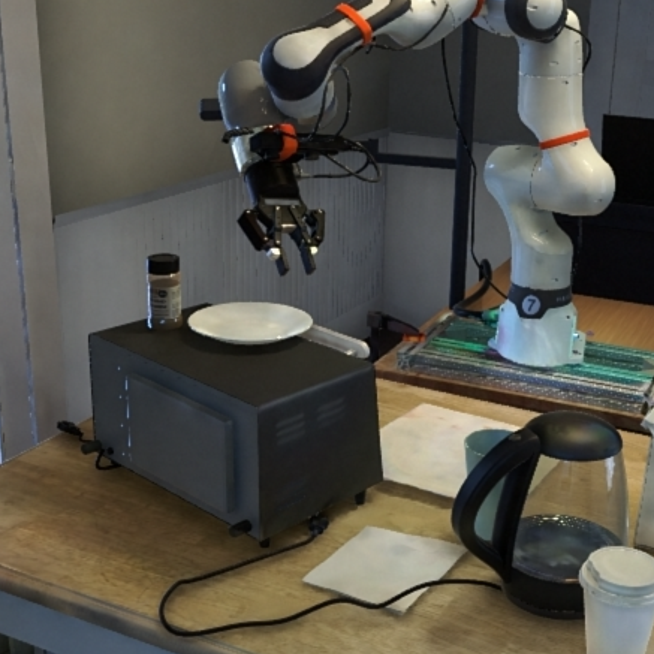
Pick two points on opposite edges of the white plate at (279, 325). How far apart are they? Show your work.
Physical size ≈ 17.0 cm
Edge pixels: (188, 323), (312, 323)
Size in pixels = 312 − 188 = 124 px
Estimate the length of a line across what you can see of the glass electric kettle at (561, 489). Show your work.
Physical size ≈ 22.2 cm
Edge pixels: (500, 580), (608, 423)
Size in pixels = √((608 − 500)² + (580 − 423)²) = 191 px
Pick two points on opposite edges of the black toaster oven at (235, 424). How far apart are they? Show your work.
Physical size ≈ 42.1 cm
Edge pixels: (91, 395), (381, 455)
Size in pixels = √((381 − 91)² + (455 − 395)²) = 296 px
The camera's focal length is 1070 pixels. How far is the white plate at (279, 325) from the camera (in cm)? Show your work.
Depth = focal length × physical size ÷ size in pixels = 1070 × 17.0 ÷ 124 = 146.7 cm
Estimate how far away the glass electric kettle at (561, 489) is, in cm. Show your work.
Depth = focal length × physical size ÷ size in pixels = 1070 × 22.2 ÷ 191 = 124.4 cm
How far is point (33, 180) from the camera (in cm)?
283.2
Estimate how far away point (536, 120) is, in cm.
185.7
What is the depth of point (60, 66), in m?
2.88
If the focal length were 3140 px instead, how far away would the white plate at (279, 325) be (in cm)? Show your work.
Depth = focal length × physical size ÷ size in pixels = 3140 × 17.0 ÷ 124 = 430.5 cm
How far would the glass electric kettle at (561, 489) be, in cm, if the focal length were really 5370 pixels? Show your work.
Depth = focal length × physical size ÷ size in pixels = 5370 × 22.2 ÷ 191 = 624.2 cm
